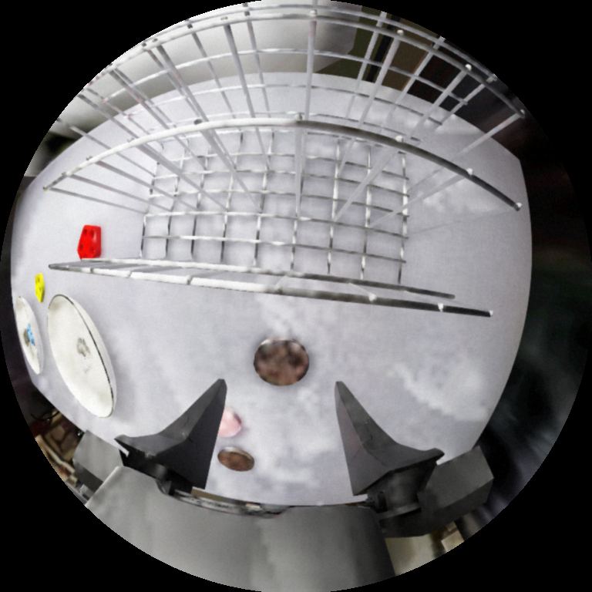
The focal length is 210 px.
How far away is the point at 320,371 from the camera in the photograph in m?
0.171

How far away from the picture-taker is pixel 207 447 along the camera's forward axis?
88 millimetres

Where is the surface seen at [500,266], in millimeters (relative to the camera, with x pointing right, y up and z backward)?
(244, 35, -156)

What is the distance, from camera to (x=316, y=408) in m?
0.178

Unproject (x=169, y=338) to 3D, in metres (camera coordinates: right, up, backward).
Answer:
(-0.122, -0.040, -0.168)

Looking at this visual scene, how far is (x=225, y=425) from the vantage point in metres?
0.174

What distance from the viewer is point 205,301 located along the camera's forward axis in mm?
163

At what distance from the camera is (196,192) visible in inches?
5.66

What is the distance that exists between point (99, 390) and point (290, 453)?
0.280 metres

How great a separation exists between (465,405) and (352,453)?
234mm

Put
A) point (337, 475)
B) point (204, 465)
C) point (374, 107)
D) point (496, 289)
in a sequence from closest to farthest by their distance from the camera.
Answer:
point (204, 465)
point (374, 107)
point (496, 289)
point (337, 475)

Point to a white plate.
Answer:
(92, 381)

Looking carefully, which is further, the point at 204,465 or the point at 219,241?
the point at 219,241

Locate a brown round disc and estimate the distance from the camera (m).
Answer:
(277, 369), 0.163 m

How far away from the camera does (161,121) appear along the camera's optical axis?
70 millimetres

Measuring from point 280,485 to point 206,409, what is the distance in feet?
0.759

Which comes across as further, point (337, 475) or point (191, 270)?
point (337, 475)

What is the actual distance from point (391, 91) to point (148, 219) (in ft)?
0.965

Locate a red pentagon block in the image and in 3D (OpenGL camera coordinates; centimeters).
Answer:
(92, 237), at (-24.1, 7.0, -15.0)

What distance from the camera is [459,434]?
192 mm

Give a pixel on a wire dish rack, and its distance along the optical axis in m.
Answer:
(375, 171), 0.060 m
